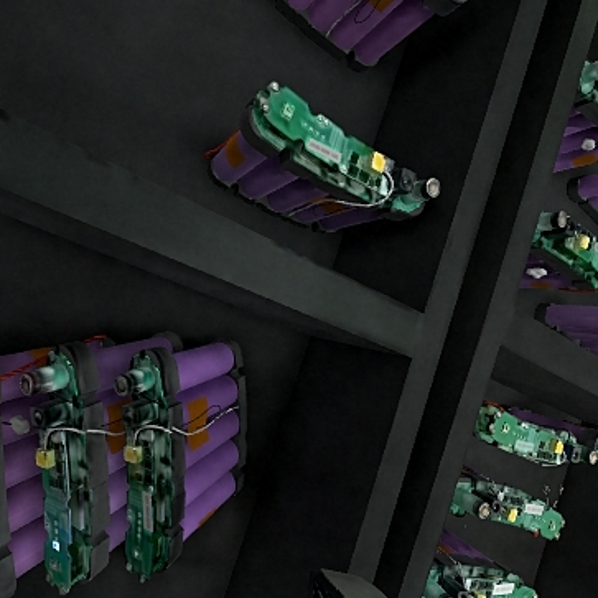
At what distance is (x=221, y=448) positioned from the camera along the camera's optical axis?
0.23m

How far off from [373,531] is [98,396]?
0.16m

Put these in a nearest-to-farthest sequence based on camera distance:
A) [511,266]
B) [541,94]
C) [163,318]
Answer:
[163,318]
[511,266]
[541,94]

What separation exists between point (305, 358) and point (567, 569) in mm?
402

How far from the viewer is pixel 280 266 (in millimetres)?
170

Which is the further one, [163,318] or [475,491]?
[475,491]

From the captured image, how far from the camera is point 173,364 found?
17.7 centimetres

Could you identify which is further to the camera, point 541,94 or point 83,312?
point 541,94

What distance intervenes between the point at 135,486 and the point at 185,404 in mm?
47

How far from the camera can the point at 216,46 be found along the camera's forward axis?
248 millimetres

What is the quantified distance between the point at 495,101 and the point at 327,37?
0.13m

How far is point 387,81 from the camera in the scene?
32.8 centimetres

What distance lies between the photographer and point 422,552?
22.5 centimetres

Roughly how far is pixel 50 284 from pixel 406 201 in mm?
217

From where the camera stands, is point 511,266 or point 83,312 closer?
point 83,312

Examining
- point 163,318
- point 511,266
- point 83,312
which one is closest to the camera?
point 83,312

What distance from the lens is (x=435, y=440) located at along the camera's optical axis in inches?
9.35

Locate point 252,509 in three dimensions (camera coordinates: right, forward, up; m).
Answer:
(-0.040, 0.274, -0.164)

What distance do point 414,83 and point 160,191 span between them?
24.7 cm

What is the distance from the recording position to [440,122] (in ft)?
0.87

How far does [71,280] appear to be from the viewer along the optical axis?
20.0cm

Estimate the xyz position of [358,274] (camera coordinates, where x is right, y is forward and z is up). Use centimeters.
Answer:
(3.6, 27.6, 1.7)

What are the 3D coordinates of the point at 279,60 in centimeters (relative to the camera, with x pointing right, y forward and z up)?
(-2.0, 27.4, 17.4)
